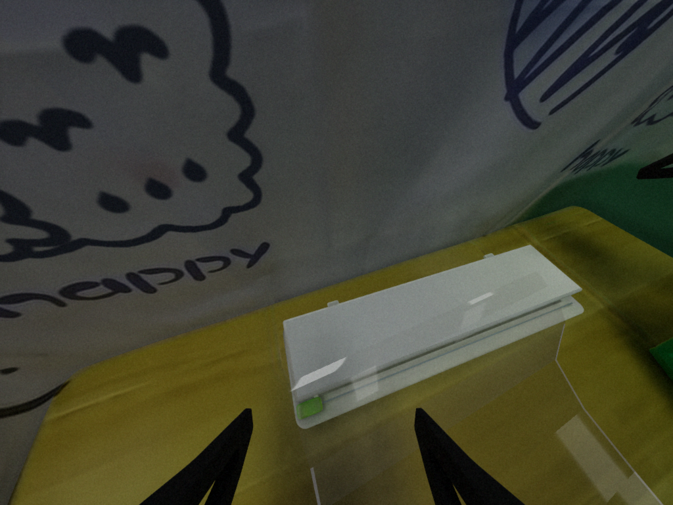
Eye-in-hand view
In the photo, the point at [303, 352] is found to the left of the gripper.
The lateral offset of the white box located at [325, 340] from the gripper fingertips is 0.4 inches left.
The point at [264, 368] sits 7.5 inches from the gripper's fingertips.
Projected onto the approach axis, the distance from the fingertips to the white box located at [325, 340] comes to 3.3 inches.
